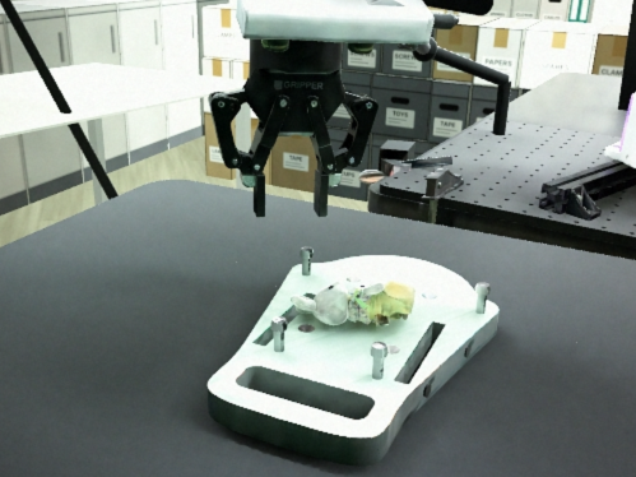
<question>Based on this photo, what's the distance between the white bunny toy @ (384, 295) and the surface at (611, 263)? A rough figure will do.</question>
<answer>13 inches</answer>
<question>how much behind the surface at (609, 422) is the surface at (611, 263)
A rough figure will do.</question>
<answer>10 inches</answer>
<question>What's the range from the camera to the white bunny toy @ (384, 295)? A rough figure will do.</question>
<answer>22 inches</answer>
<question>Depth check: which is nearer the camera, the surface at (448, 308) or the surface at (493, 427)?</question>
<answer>the surface at (493, 427)</answer>
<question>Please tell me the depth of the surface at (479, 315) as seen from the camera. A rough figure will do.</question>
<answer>23 inches</answer>
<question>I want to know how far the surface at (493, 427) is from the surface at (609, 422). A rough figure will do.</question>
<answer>3 inches</answer>
